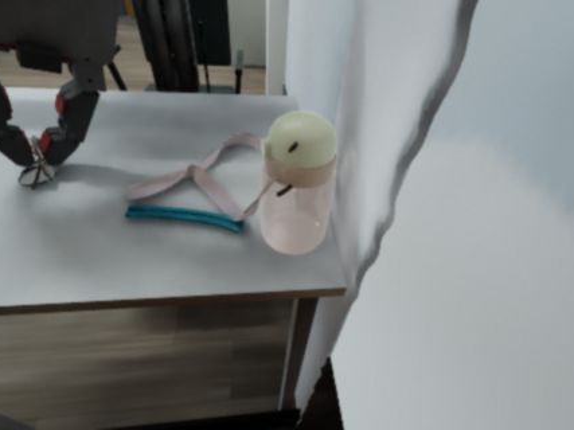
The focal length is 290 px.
**Question:** Would you say the pale pink strap @ (x=226, y=206) lies more than 700 millimetres from where the camera is? (yes/no)
**Answer:** No.

**Question:** Find the depth of the translucent pale pink bottle @ (x=296, y=202). I need it in millimetres.
**Answer:** 329 millimetres.

**Question:** closest to cam between pixel (x=288, y=135) and pixel (x=219, y=4)?
**Answer:** Pixel (x=288, y=135).

**Question:** Say how much deeper pixel (x=70, y=215) sits than pixel (x=305, y=163). I need it in millimetres.
**Answer:** 129 millimetres.

**Question:** The teal blue strip @ (x=191, y=217) closer than 200 millimetres to the lens? (yes/no)
**Answer:** No.

**Question:** how far away is the teal blue strip @ (x=191, y=217) from the pale pink strap @ (x=226, y=206)
I need it in millimetres.
**Answer:** 55 millimetres.

